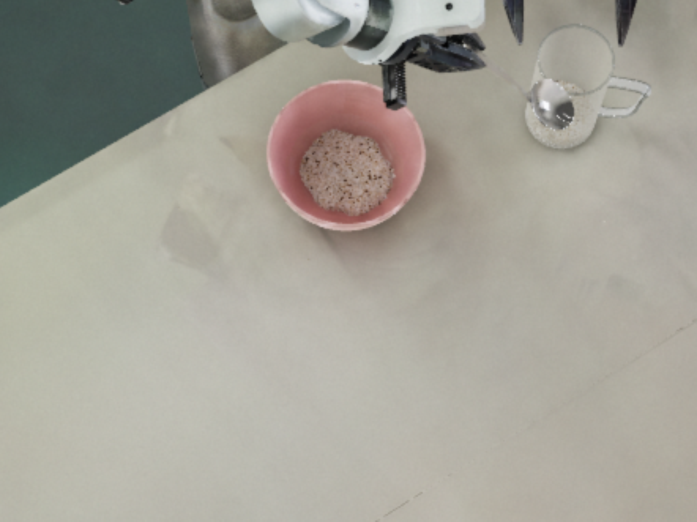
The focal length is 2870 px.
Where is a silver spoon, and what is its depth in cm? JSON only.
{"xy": [559, 117], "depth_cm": 230.2}
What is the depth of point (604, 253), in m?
2.448
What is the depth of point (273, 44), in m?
2.688
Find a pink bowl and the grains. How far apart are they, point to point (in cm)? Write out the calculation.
Pink bowl: at (396, 130), depth ≈ 245.8 cm
Grains: at (335, 180), depth ≈ 245.3 cm
Offset across the image ≈ 6.8 cm
Depth offset = 245.8 - 245.3 = 0.5 cm
Total distance = √(offset across the image² + depth offset²) = √(6.8² + 0.5²) = 6.8 cm
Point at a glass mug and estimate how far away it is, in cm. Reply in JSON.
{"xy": [573, 49], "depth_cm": 243.2}
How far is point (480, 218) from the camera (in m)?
2.458
